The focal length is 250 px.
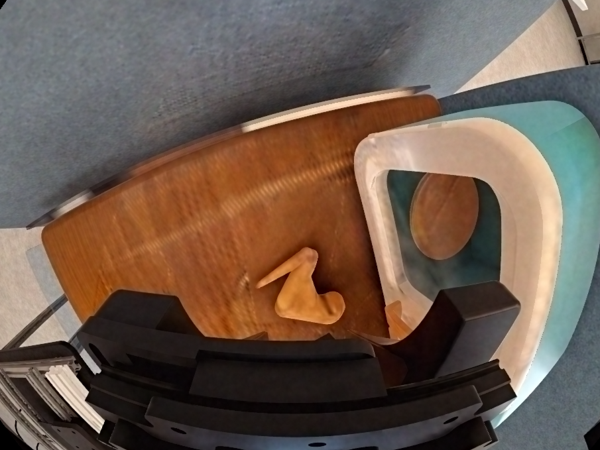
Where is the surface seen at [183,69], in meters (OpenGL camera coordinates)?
(-0.065, 0.085, -0.112)

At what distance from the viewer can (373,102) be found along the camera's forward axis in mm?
188

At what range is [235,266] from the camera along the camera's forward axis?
7.34 inches

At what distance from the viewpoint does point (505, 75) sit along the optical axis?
3.127 ft

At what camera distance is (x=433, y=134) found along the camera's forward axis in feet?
0.277

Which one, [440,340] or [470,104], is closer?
[440,340]

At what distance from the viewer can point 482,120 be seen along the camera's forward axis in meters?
0.065

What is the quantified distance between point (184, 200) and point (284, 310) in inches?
4.28

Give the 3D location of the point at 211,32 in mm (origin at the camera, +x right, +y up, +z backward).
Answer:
(-45, 94, -95)

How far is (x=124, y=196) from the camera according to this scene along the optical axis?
0.157 m

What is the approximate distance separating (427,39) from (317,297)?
0.773 ft

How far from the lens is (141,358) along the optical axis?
0.128 ft

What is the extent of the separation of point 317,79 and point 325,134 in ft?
0.168

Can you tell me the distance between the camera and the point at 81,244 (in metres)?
0.155

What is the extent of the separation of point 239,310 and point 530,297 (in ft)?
0.627

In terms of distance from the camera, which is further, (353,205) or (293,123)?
(353,205)
